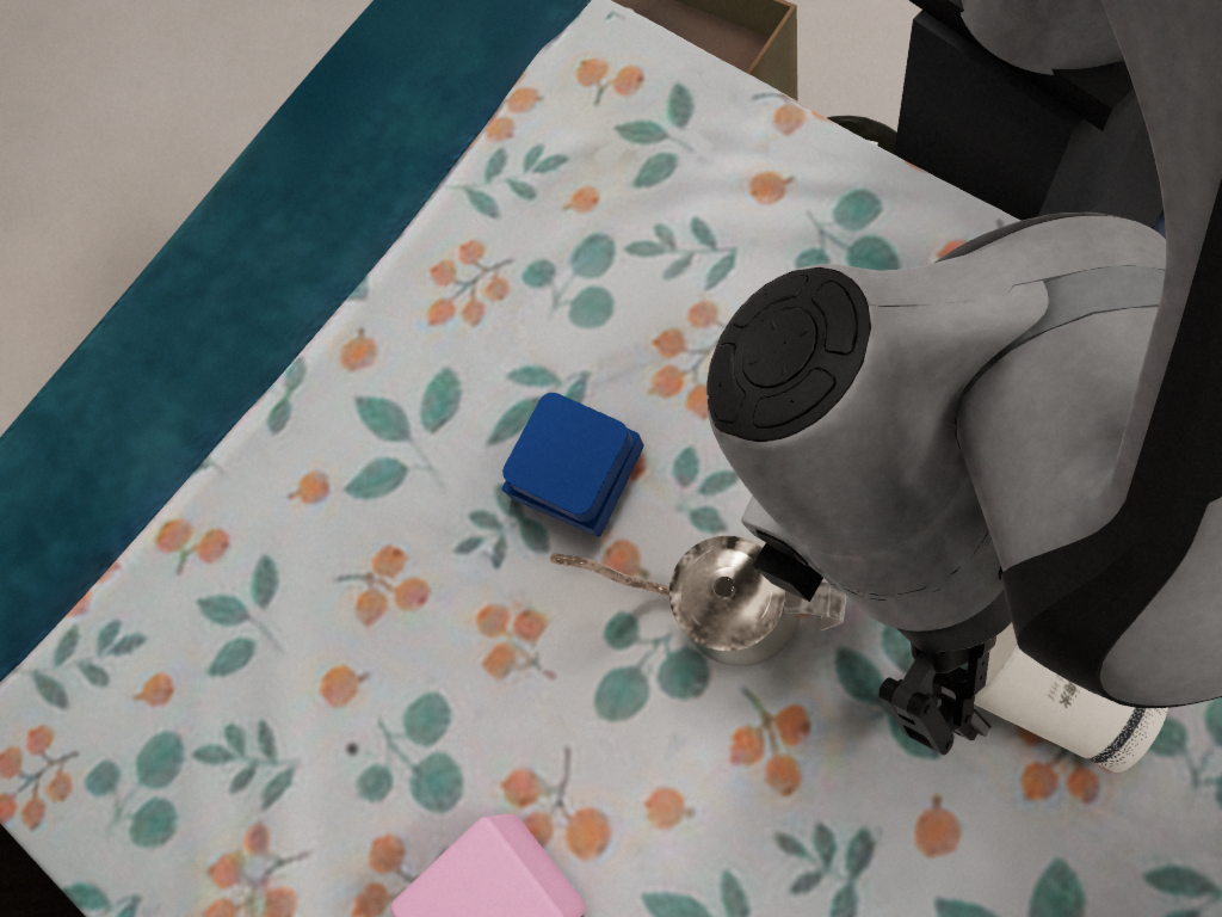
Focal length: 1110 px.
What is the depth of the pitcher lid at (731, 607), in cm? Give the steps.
Physical size ≈ 6.5 cm
Edges: (697, 543), (751, 645)
Size in the image = √((751 − 697)² + (645 − 543)²) = 115 px
Depth = focal length × physical size ÷ size in the image = 1110 × 6.5 ÷ 115 = 62.7 cm
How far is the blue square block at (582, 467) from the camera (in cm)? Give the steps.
Physical size ≈ 7.6 cm
Edges: (519, 437), (624, 488)
Size in the image = √((624 − 519)² + (488 − 437)²) = 117 px
Depth = focal length × physical size ÷ size in the image = 1110 × 7.6 ÷ 117 = 72.1 cm
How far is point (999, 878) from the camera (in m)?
0.624
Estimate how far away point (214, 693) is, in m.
0.732
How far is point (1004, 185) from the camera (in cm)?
86.4
